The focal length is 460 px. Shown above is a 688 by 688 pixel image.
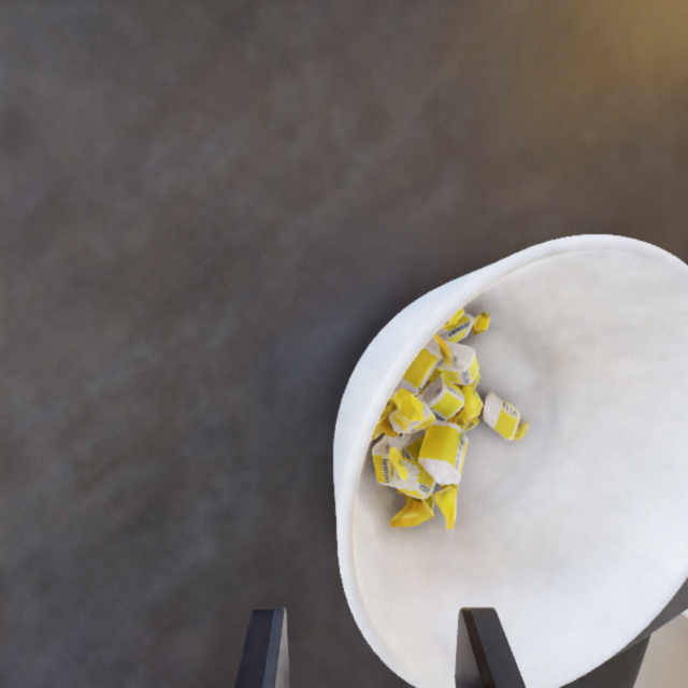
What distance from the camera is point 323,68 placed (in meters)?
0.17

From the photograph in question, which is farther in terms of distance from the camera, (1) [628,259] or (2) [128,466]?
(2) [128,466]

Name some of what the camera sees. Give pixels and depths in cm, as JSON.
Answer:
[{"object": "sweet", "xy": [414, 486], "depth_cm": 18.6}]

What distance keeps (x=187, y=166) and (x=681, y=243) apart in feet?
0.83

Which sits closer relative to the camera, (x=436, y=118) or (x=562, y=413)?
(x=436, y=118)

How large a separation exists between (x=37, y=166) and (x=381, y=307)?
0.13 meters

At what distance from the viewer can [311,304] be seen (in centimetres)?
19.0

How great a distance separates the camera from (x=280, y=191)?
177 mm

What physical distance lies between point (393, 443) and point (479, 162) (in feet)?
0.41

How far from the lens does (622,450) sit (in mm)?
208

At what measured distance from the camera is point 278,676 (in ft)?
0.27

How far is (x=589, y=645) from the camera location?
179mm

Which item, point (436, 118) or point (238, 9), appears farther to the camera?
point (436, 118)

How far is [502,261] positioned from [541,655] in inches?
6.05

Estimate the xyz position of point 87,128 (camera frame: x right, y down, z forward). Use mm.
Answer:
(-84, -71, 153)

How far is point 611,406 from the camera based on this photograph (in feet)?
0.69

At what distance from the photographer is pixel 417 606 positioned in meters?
0.18

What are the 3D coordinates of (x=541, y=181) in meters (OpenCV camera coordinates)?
(0.091, -0.075, 0.214)
